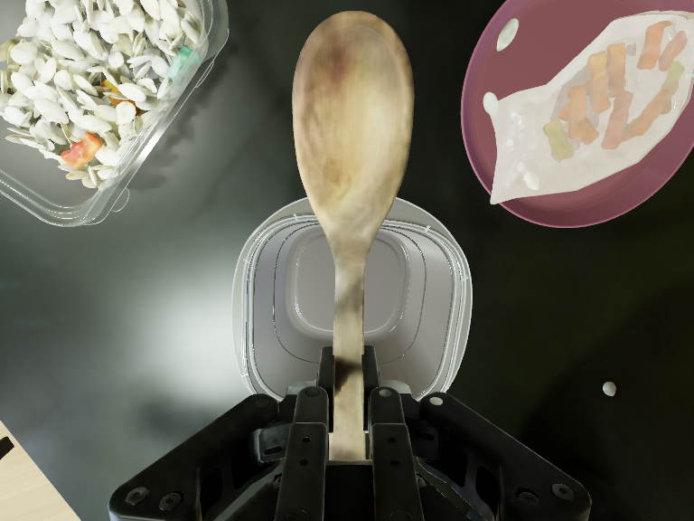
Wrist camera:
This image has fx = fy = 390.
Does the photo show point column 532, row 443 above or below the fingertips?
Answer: Below.
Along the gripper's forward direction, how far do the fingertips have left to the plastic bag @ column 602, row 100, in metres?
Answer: 0.12 metres.
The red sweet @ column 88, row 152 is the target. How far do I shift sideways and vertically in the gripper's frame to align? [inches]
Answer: Left: 7 inches and up: 4 inches.
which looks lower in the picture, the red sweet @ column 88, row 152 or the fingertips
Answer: The fingertips.
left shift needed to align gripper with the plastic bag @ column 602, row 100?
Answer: No.
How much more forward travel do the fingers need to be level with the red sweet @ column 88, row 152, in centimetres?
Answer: 11 centimetres.
